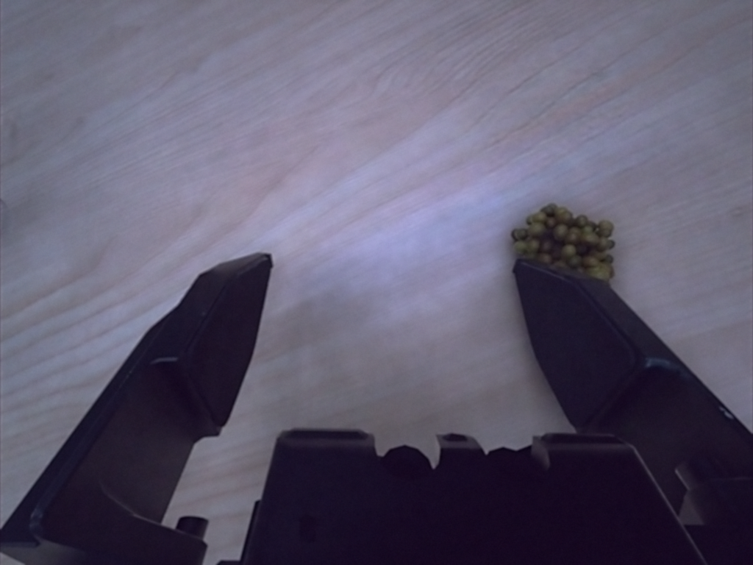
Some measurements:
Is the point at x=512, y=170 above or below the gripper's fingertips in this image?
Above.
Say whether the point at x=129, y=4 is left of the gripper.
Yes.
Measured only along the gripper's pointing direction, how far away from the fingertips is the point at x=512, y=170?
Approximately 1.4 inches.
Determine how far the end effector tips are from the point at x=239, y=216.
Approximately 3.1 inches.
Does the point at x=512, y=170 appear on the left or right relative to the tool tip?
Right.
